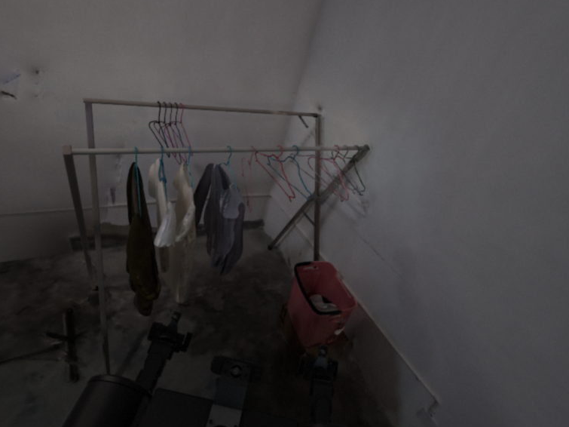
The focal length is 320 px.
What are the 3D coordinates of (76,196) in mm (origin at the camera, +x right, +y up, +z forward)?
(-827, 67, 1262)

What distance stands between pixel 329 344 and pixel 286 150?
122.9cm

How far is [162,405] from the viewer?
537mm

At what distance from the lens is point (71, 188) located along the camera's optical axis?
47.82 inches

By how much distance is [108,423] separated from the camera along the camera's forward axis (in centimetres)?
50.6

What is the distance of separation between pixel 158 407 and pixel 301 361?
25.49 inches

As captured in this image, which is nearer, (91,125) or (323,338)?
(91,125)

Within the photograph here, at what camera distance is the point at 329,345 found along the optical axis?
1963 mm

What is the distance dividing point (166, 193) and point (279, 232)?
1.59 m

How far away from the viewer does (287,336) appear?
214.6 cm

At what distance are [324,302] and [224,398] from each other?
158.7cm

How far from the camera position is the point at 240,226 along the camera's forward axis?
4.680 feet

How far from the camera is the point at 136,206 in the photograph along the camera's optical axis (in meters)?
1.22

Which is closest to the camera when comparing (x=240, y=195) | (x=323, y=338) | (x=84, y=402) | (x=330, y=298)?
(x=84, y=402)

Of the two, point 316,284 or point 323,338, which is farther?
point 316,284

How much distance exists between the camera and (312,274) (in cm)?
211.0

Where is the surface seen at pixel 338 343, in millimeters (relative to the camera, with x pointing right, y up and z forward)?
(339, -812, 1983)
